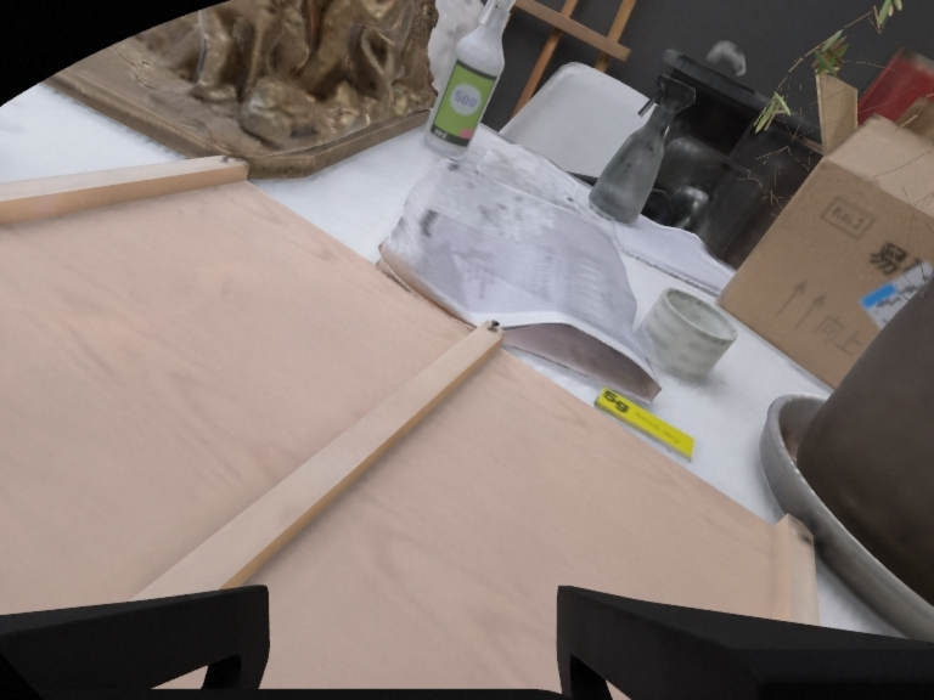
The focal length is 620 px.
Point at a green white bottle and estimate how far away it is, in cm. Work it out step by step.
Location: (461, 103)
Edge pixels: (446, 71), (494, 89)
Apparent size = √((494 − 446)² + (89 − 71)²) = 51 px
Real size ≈ 6.7 cm
Depth = focal length × real size ÷ apparent size = 620 × 6.7 ÷ 51 = 81.5 cm
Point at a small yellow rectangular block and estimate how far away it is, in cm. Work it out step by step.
Location: (647, 423)
Edge pixels: (598, 395), (693, 451)
Apparent size = √((693 − 598)² + (451 − 395)²) = 110 px
Real size ≈ 8.8 cm
Depth = focal length × real size ÷ apparent size = 620 × 8.8 ÷ 110 = 49.6 cm
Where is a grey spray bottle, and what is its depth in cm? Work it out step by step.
Location: (624, 175)
Edge pixels: (616, 152), (656, 175)
Apparent size = √((656 − 616)² + (175 − 152)²) = 46 px
Real size ≈ 6.7 cm
Depth = focal length × real size ÷ apparent size = 620 × 6.7 ÷ 46 = 90.3 cm
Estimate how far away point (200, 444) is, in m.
0.314
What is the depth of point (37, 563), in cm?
24.0
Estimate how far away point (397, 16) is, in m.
0.649
